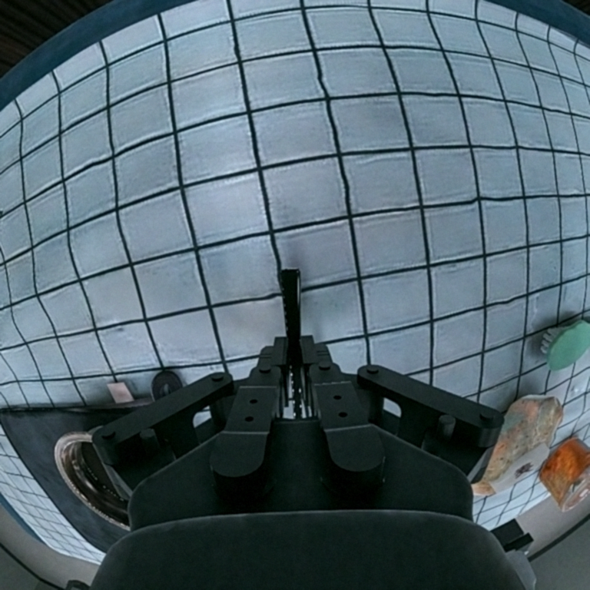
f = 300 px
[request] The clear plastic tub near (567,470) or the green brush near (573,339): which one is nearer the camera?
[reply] It looks like the green brush is nearer.
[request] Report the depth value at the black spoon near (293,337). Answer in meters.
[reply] Around 0.155 meters.
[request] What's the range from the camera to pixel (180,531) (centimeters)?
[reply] The camera is 2.4 centimeters from pixel (180,531).
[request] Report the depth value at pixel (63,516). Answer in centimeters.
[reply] Its depth is about 24.4 centimeters.
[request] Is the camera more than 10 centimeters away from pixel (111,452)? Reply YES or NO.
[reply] NO
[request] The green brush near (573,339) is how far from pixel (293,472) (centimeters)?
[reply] About 27.3 centimeters.
